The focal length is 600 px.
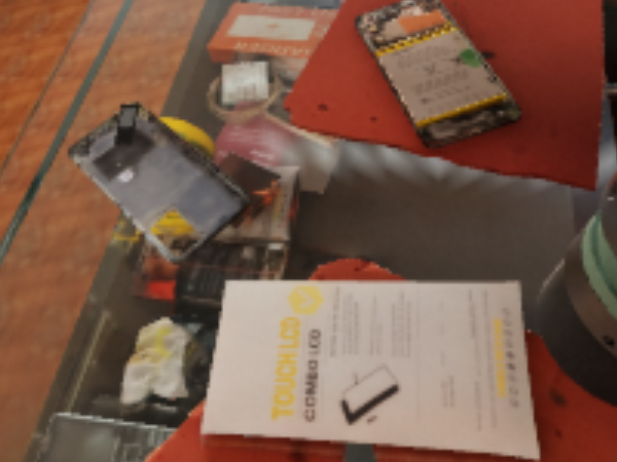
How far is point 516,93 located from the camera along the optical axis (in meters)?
0.445

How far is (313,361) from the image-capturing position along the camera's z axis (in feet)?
1.111

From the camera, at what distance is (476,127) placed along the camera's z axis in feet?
1.401

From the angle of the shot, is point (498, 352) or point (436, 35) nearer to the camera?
point (498, 352)

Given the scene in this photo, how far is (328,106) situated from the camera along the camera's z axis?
46.7cm

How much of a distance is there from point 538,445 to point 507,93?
0.246m

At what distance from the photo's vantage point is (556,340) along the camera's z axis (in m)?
0.234

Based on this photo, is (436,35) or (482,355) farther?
(436,35)

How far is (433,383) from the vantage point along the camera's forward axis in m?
0.323

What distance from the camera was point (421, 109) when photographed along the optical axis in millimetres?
442

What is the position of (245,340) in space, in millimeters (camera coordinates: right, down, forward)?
(-38, 64, 353)

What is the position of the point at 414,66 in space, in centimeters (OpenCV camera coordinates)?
(8.1, -12.8, 46.7)

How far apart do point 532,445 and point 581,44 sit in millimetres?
308

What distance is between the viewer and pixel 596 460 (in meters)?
0.306

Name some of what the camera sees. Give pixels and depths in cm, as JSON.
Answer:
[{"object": "gray phone back cover", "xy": [168, 158], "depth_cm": 46.7}, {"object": "red work mat", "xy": [559, 121], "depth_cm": 42.6}]

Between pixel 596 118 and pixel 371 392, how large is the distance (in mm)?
251

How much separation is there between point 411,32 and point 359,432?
1.058 feet

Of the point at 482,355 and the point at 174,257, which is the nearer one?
the point at 482,355
